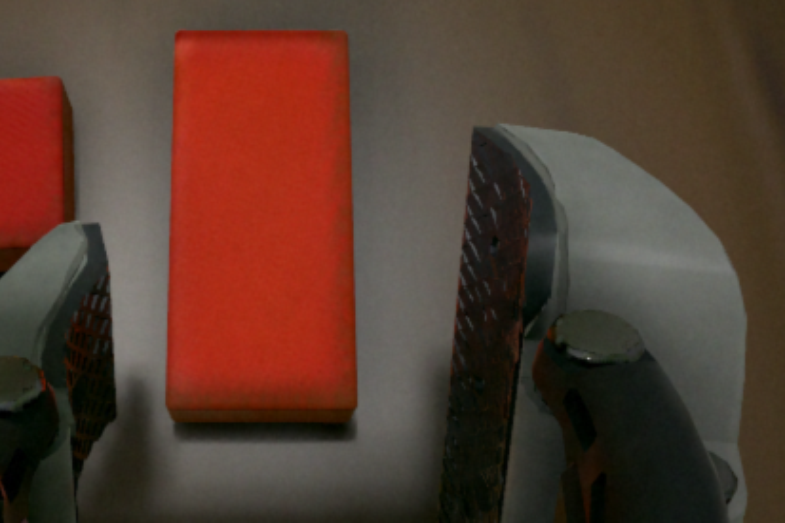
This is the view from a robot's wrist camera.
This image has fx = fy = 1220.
**Question:** What forward advance puts the fingertips level with the red block at pixel (x=272, y=143)?
(a) 0.04 m
(b) 0.02 m
(c) 0.07 m
(d) 0.01 m
**Answer:** a

